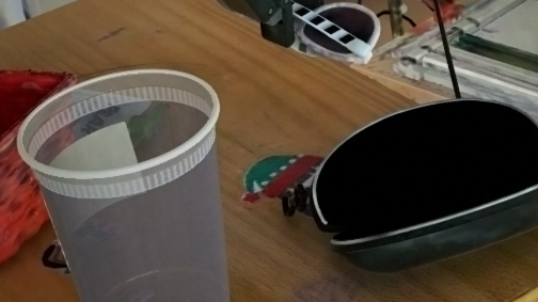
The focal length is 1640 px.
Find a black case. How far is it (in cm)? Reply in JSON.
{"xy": [505, 174], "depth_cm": 102.8}
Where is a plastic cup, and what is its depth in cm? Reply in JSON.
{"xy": [145, 174], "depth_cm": 89.8}
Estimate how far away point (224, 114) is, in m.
1.220
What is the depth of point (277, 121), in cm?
120.1
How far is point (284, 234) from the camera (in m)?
1.067
